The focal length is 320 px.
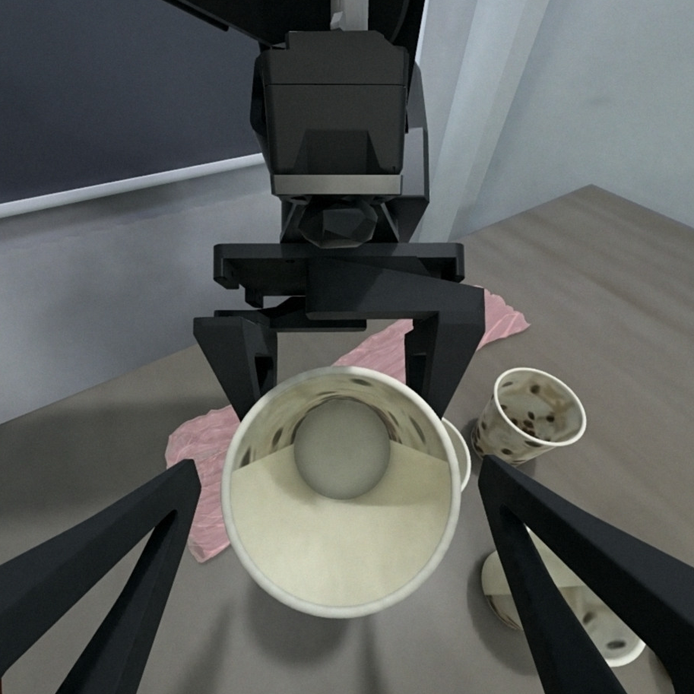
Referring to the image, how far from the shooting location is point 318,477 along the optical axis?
0.600 ft

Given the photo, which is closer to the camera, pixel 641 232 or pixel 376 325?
pixel 376 325

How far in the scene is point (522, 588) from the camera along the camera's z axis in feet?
0.269

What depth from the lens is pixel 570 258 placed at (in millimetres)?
590

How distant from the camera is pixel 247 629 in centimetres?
24.2

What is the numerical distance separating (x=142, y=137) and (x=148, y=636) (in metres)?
0.752

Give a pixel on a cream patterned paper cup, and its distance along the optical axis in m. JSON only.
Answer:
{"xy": [379, 464], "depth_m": 0.185}

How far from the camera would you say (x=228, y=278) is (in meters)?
0.130

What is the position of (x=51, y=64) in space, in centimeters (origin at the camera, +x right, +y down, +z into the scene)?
(-43.1, -41.0, 48.0)

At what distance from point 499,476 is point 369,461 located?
0.102m

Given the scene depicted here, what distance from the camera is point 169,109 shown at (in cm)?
58.7

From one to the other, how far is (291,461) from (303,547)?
0.188ft

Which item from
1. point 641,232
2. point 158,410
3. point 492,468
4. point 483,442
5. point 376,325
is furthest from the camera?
point 641,232

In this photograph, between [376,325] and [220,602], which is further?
[376,325]

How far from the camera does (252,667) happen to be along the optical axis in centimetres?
22.8

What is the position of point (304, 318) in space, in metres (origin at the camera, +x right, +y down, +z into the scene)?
(-0.023, -0.015, 0.171)

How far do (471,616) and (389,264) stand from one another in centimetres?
29.4

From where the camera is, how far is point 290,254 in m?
0.126
